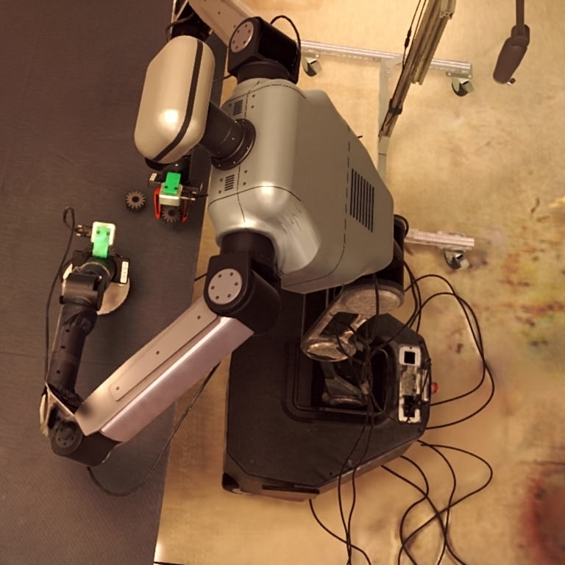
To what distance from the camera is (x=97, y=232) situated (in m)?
1.685

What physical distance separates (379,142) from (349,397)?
1.039 metres

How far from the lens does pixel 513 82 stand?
255.8 centimetres

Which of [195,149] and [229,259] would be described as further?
[195,149]

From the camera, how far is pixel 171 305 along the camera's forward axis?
185.0 centimetres

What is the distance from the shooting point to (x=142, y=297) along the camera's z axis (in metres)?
1.850

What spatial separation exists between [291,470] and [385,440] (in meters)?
0.265

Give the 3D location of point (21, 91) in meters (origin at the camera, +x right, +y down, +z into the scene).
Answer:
(-0.595, -0.435, 2.027)

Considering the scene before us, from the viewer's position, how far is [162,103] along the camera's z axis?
4.187 ft

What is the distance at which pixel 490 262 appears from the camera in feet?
9.903

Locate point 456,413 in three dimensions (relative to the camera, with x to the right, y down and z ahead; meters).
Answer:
(0.543, 0.410, 2.776)

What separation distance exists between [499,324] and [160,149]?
6.151 feet

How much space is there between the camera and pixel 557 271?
303.3cm

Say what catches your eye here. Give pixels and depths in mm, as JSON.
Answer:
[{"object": "silver planetary gear", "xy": [169, 221], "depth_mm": 1867}]

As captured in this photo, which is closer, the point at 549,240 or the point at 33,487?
the point at 33,487

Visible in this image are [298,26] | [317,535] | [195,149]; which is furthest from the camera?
[298,26]

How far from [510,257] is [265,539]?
126.5 centimetres

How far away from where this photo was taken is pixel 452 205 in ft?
10.157
